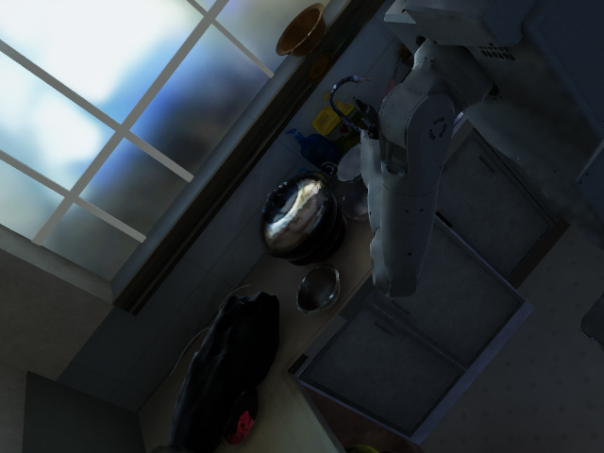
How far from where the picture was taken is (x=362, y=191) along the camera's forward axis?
2021 millimetres

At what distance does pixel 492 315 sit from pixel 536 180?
942mm

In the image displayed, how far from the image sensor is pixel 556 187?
1261mm

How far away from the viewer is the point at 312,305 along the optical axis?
189.2cm

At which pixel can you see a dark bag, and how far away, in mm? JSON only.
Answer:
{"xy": [233, 334], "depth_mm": 1943}

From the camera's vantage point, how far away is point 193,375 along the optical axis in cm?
200.1

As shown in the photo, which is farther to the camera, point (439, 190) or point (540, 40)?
point (439, 190)

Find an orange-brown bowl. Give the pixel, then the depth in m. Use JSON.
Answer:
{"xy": [295, 36], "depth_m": 2.170}

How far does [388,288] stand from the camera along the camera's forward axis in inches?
51.53

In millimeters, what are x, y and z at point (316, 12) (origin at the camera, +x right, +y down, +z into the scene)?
(55, -810, 2093)

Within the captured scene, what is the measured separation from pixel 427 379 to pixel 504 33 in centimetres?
160.8

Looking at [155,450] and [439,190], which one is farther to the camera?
[439,190]

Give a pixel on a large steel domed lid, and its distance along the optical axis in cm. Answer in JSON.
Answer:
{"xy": [296, 214], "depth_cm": 184.0}

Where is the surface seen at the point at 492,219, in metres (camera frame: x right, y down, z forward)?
(0.725, -0.027, 2.105)

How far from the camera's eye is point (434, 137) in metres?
1.022

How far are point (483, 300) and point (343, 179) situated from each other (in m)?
0.694

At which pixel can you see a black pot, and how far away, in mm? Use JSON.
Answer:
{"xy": [330, 228], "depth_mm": 1889}

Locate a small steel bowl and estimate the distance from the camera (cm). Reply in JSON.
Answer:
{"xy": [327, 286], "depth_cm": 191.7}

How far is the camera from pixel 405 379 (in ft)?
6.793

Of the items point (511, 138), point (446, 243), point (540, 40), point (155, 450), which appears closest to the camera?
point (540, 40)

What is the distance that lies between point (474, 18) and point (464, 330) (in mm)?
1546

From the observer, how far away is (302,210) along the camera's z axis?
183.6 centimetres
